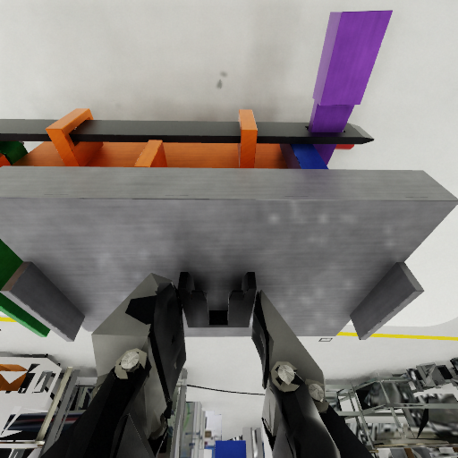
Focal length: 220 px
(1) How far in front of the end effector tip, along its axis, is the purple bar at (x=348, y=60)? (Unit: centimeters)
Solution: Roughly 3.6cm.
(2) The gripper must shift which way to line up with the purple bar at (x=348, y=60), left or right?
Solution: Right.
